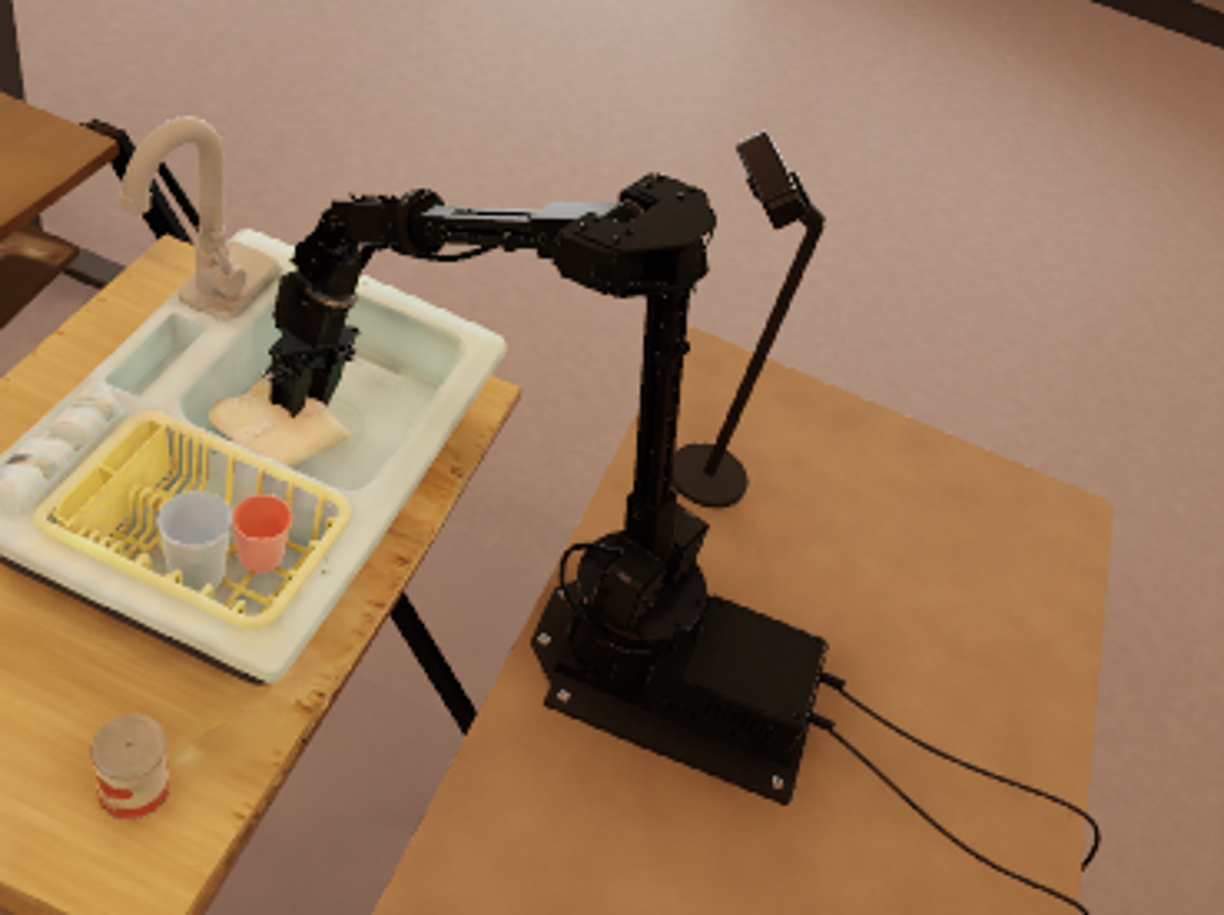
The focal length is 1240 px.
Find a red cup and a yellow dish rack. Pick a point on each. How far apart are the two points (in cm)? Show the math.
Red cup: pixel (253, 528), depth ≈ 92.6 cm
Yellow dish rack: pixel (81, 502), depth ≈ 88.4 cm
Offset across the image ≈ 11.6 cm
Depth offset = 92.6 − 88.4 = 4.2 cm
Distance = √(offset across the image² + depth offset²) = √(11.6² + 4.2²) = 12.3 cm
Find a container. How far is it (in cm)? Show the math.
Location: (140, 767)
Edge pixels: (125, 716), (134, 818)
Apparent size = √((134 − 125)² + (818 − 716)²) = 102 px
Actual size ≈ 6.9 cm
Depth = focal length × actual size / apparent size = 1240 × 6.9 / 102 = 83.9 cm
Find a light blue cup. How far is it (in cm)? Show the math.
Location: (187, 532)
Edge pixels: (163, 542), (228, 542)
Apparent size = 228 − 163 = 65 px
Actual size ≈ 4.3 cm
Depth = focal length × actual size / apparent size = 1240 × 4.3 / 65 = 82.0 cm
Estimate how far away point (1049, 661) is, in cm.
108.6
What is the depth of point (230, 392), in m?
1.035
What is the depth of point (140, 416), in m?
0.930
